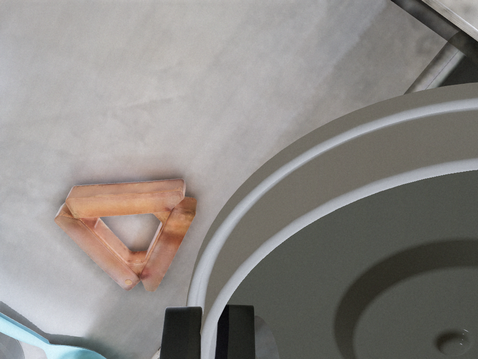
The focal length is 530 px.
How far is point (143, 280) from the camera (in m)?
0.350
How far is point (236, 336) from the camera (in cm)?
9.6
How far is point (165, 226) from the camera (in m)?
0.328
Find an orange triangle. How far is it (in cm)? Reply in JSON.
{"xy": [167, 199], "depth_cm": 31.6}
